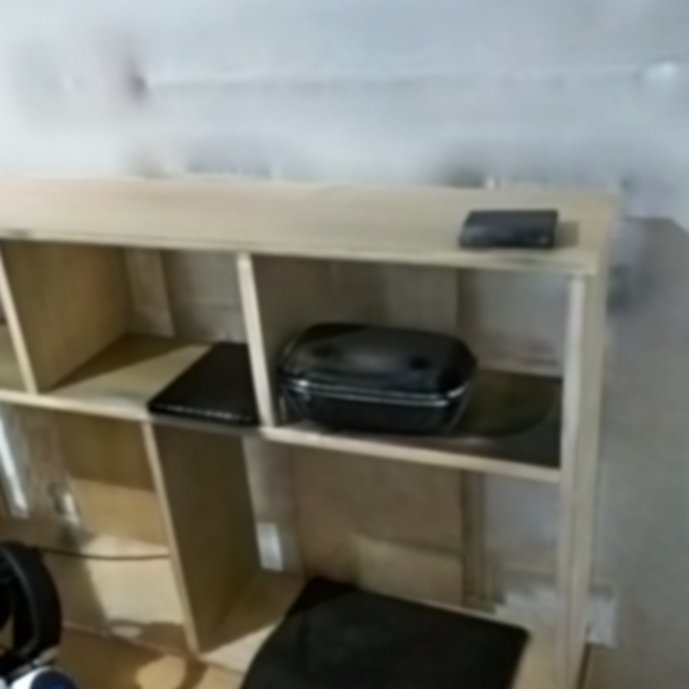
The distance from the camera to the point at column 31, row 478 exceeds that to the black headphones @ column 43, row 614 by 622 mm.
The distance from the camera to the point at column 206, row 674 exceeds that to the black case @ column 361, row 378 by 342 mm.
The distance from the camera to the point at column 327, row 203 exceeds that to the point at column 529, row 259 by 237 mm.
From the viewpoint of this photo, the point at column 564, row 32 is 1080 mm away.
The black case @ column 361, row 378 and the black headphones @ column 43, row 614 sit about 581 mm from each other.
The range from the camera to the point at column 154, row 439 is 1254 mm.
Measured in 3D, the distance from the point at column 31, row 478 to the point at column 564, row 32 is 1386 mm.
